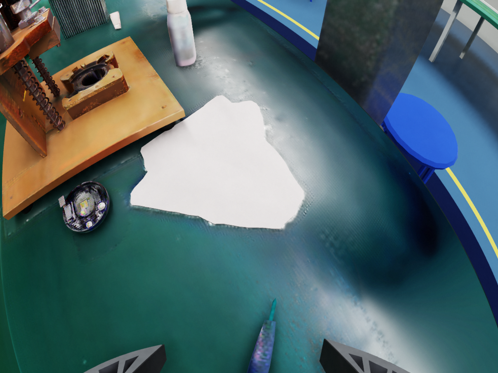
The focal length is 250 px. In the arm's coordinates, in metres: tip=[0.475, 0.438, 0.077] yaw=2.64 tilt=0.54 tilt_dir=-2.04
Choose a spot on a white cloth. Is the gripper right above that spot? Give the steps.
White cloth: at (211, 181)
Spot straight below the gripper: (243, 348)
Offset right in the picture ≈ -0.021 m
Offset up in the picture ≈ 0.113 m
Picture right, in the arm's axes = (cos(yaw), sin(yaw)) = (cos(2.64), sin(2.64)) = (-0.877, 0.481)
Picture up, in the arm's axes = (-sin(yaw), cos(yaw)) = (-0.481, -0.877)
Move = offset right * picture right + offset up * picture up = -0.021 * (-0.877, 0.481) + 0.113 * (-0.481, -0.877) = (-0.036, -0.109) m
Target = tip + move = (0.475, 0.438) + (-0.036, -0.109) = (0.439, 0.329) m
Distance to move = sqrt((-0.036)^2 + (-0.109)^2) = 0.115 m
Lined up (within 0.02 m)? 0.115 >= 0.02, so no
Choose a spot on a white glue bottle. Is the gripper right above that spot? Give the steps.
White glue bottle: at (182, 44)
Spot straight below the gripper: (243, 348)
Offset right in the picture ≈ -0.058 m
Offset up in the picture ≈ 0.264 m
Picture right, in the arm's axes = (cos(yaw), sin(yaw)) = (cos(2.64), sin(2.64)) = (-0.877, 0.481)
Picture up, in the arm's axes = (-sin(yaw), cos(yaw)) = (-0.481, -0.877)
Move = offset right * picture right + offset up * picture up = -0.058 * (-0.877, 0.481) + 0.264 * (-0.481, -0.877) = (-0.076, -0.259) m
Target = tip + move = (0.475, 0.438) + (-0.076, -0.259) = (0.399, 0.179) m
Distance to move = sqrt((-0.076)^2 + (-0.259)^2) = 0.270 m
Lined up (within 0.02 m)? 0.270 >= 0.02, so no
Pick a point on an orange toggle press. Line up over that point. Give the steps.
Orange toggle press: at (46, 120)
Spot straight below the gripper: (243, 348)
Offset right in the picture ≈ -0.193 m
Offset up in the picture ≈ 0.178 m
Picture right, in the arm's axes = (cos(yaw), sin(yaw)) = (cos(2.64), sin(2.64)) = (-0.877, 0.481)
Picture up, in the arm's axes = (-sin(yaw), cos(yaw)) = (-0.481, -0.877)
Move = offset right * picture right + offset up * picture up = -0.193 * (-0.877, 0.481) + 0.178 * (-0.481, -0.877) = (0.084, -0.249) m
Target = tip + move = (0.475, 0.438) + (0.084, -0.249) = (0.559, 0.189) m
Distance to move = sqrt(0.084^2 + (-0.249)^2) = 0.263 m
Lined up already (within 0.02 m)? 0.263 >= 0.02, so no
